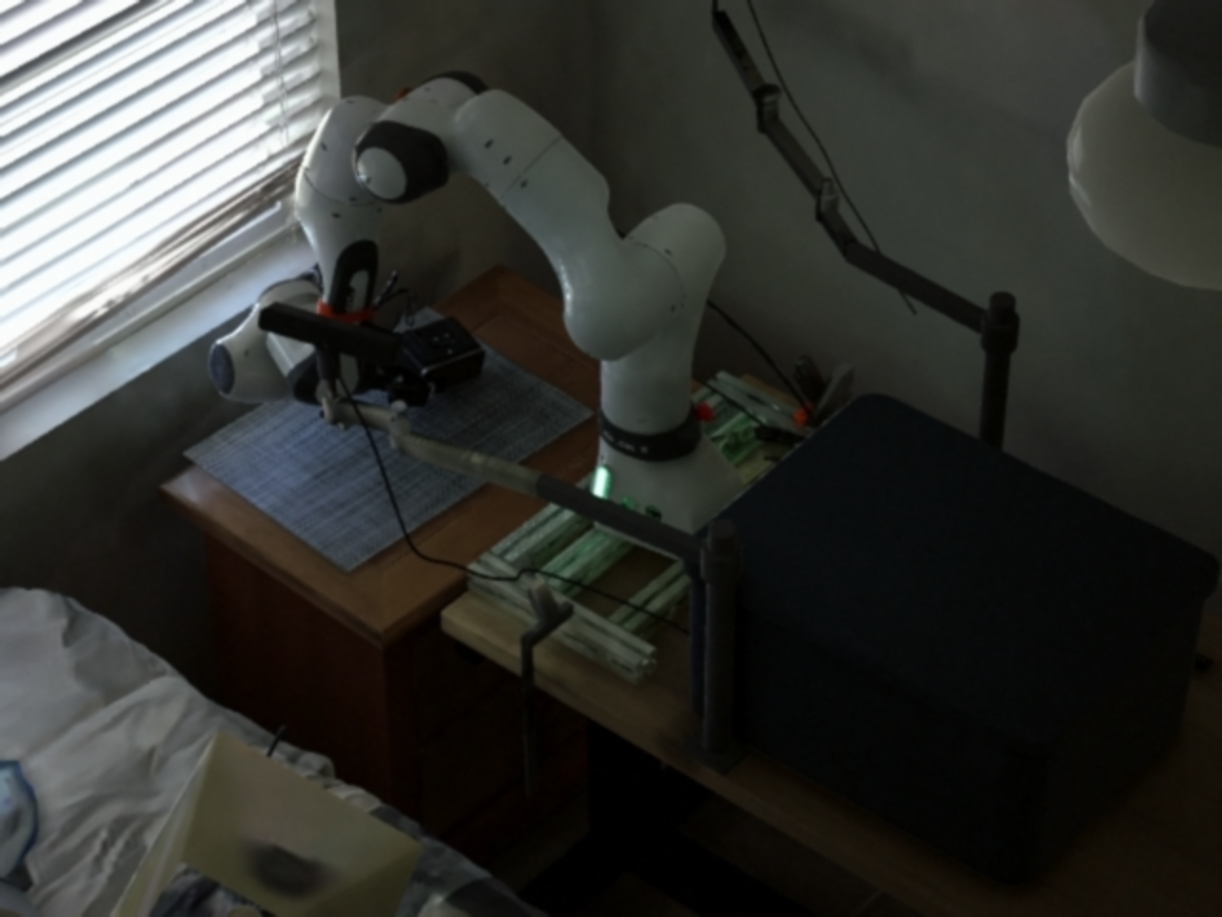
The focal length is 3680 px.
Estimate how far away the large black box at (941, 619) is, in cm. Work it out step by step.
Actual span: about 45.1 cm
Endpoints: (852, 804), (1020, 460)
Apparent span = sqrt((1020 - 852)^2 + (804 - 460)^2) = 383 px
Distance from the camera = focal length * actual span / apparent span = 3680 * 45.1 / 383 = 433.3 cm
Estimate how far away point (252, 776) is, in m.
3.874
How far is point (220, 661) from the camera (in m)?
5.078
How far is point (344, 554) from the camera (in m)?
4.761
